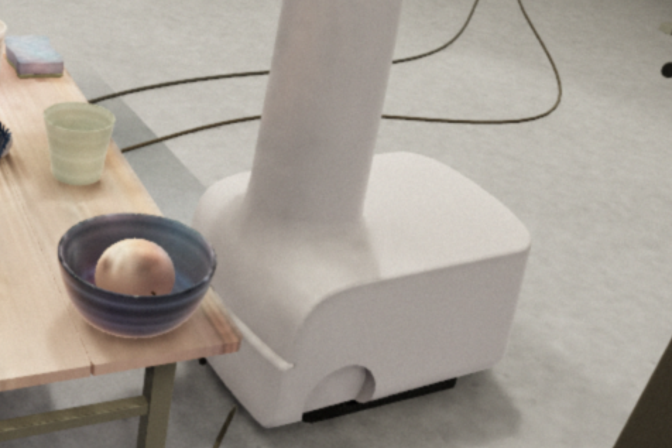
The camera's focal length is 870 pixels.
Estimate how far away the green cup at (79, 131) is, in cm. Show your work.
Physical size ≈ 10.6 cm
Opposite edges: (79, 101), (79, 185)
Apparent size = 185 − 101 = 84 px
Distance from the camera = focal length × physical size ÷ apparent size = 870 × 10.6 ÷ 84 = 109.8 cm
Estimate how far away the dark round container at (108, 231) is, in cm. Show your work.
Physical size ≈ 13.7 cm
Opposite edges: (61, 274), (214, 274)
Apparent size = 214 − 61 = 153 px
Distance from the camera = focal length × physical size ÷ apparent size = 870 × 13.7 ÷ 153 = 77.9 cm
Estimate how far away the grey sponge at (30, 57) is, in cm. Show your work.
Physical size ≈ 8.6 cm
Opposite edges: (5, 57), (61, 57)
Apparent size = 61 − 5 = 56 px
Distance from the camera = focal length × physical size ÷ apparent size = 870 × 8.6 ÷ 56 = 133.6 cm
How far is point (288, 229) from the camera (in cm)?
126.1
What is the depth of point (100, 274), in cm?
80.6
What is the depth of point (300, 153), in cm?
120.2
